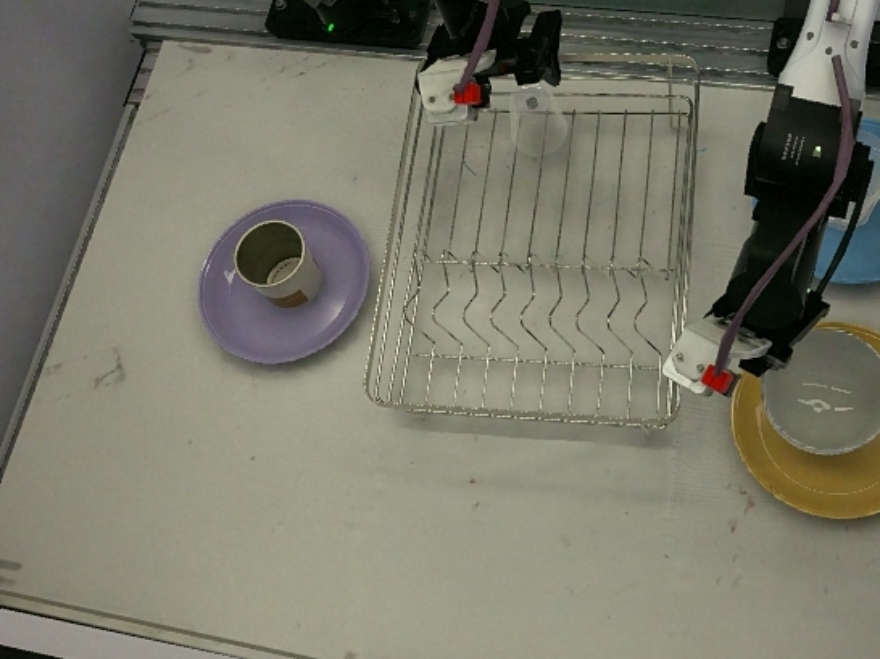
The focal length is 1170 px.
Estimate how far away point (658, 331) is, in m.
1.208
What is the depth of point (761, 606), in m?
1.083
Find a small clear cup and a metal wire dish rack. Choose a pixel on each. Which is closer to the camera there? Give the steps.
Small clear cup: at (543, 115), depth: about 123.1 cm
Metal wire dish rack: at (553, 418), depth: about 108.5 cm
Compare the depths: 108.5 < 123.1
Closer to the camera: metal wire dish rack
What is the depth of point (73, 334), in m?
1.320
